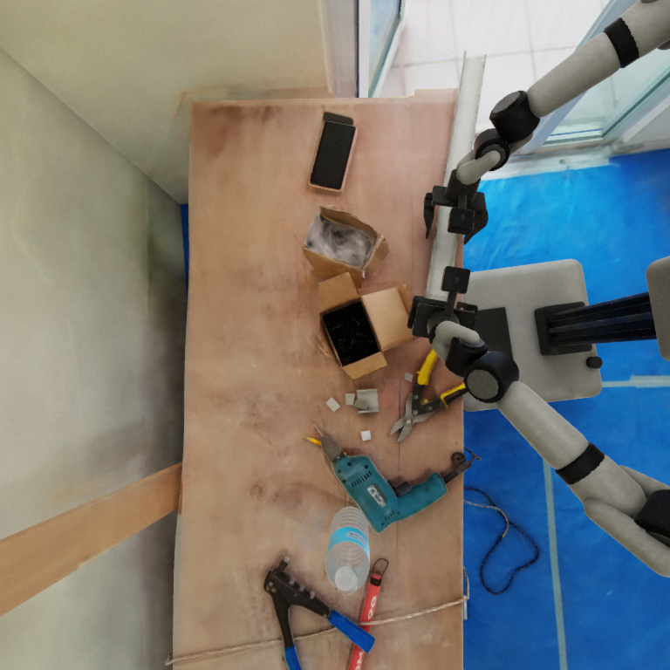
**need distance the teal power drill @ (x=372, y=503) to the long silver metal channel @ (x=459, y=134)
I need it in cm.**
82 centimetres

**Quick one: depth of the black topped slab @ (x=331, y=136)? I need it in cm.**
95 centimetres

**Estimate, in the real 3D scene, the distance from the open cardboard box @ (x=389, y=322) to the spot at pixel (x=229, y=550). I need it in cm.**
60 centimetres

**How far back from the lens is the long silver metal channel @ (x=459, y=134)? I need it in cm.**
95 centimetres

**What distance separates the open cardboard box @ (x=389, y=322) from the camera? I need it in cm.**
86 centimetres

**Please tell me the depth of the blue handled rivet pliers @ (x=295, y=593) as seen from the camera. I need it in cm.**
88 centimetres

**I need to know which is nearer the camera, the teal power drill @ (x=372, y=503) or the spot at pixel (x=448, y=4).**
the teal power drill @ (x=372, y=503)

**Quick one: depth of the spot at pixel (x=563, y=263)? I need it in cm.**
143 centimetres

